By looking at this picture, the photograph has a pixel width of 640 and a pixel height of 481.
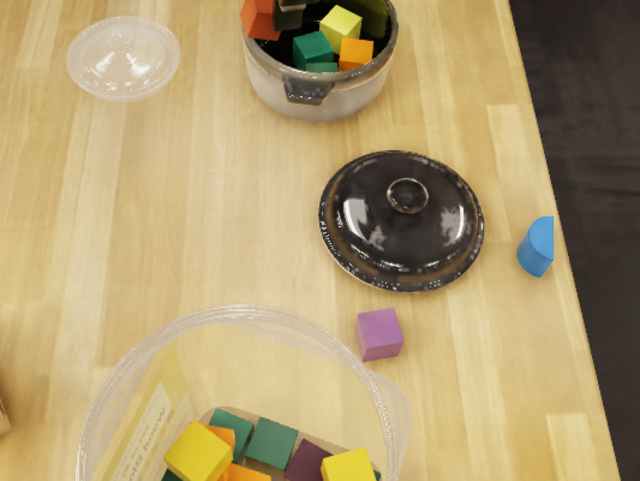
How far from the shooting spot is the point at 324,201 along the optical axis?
54.4 cm

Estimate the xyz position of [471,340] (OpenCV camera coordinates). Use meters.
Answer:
(0.105, 0.069, 0.504)

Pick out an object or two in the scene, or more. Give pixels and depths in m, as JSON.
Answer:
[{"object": "yellow block", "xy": [195, 451], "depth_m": 0.376}, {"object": "clear round lid", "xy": [120, 55], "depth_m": 0.589}, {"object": "blue block", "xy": [532, 255], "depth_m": 0.516}, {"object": "green block", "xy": [271, 453], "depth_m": 0.428}, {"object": "black pot lid", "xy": [390, 237], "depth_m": 0.515}, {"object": "purple block", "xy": [370, 331], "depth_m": 0.474}]

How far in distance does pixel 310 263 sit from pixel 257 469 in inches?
5.93

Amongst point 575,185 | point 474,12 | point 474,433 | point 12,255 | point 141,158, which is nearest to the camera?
point 474,433

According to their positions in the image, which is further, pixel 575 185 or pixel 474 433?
pixel 575 185

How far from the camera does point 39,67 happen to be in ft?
1.987

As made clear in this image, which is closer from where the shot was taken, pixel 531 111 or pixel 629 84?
pixel 531 111

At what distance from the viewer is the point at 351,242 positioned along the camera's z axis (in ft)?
1.685

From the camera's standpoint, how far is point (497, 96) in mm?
619

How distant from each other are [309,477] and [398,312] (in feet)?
0.456

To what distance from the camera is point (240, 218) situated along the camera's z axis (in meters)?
0.543

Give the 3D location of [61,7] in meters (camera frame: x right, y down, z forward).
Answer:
(-0.228, -0.206, 0.642)

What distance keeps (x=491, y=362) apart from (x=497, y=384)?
0.051 feet

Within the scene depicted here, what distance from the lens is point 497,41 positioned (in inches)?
25.67

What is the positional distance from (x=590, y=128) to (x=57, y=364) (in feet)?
4.511

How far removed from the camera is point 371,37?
0.627 meters

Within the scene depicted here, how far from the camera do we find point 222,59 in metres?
0.622
